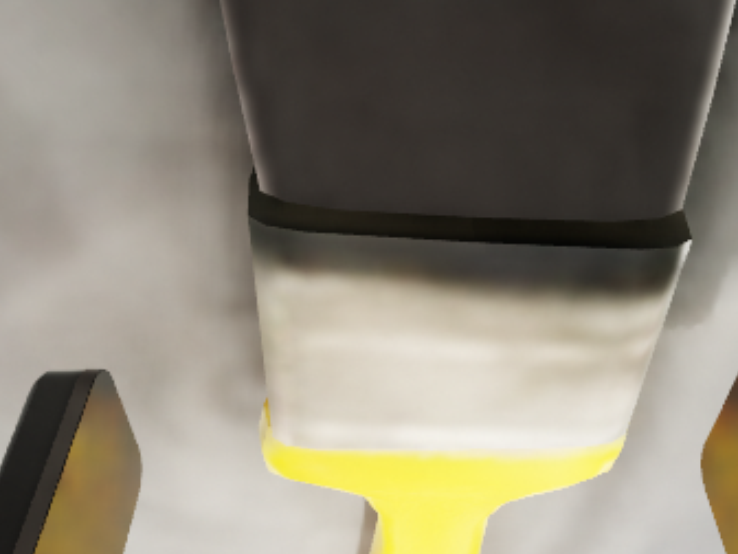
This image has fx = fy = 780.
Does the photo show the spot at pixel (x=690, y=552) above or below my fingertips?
Below
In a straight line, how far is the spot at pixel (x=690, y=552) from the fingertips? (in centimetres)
8.9 cm
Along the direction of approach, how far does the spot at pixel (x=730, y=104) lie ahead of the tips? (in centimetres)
0.9 cm
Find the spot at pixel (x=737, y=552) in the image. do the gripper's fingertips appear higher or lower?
Higher
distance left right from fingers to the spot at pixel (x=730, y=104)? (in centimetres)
Right by 3.2 cm
